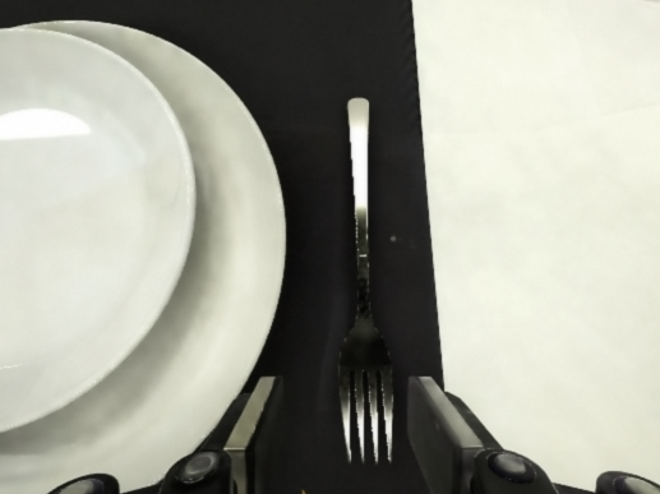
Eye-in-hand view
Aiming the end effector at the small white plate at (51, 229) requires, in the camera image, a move up.
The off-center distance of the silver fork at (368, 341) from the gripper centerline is 0.5 inches right.
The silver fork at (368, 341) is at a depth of 5.9 inches.
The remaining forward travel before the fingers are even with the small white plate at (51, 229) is 2.1 inches.
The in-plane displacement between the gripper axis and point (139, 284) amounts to 3.7 inches left and 1.4 inches up.
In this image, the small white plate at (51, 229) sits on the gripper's left.
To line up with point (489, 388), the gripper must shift right.
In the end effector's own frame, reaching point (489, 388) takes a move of 2.9 inches right, 0.7 inches down and 1.8 inches forward.
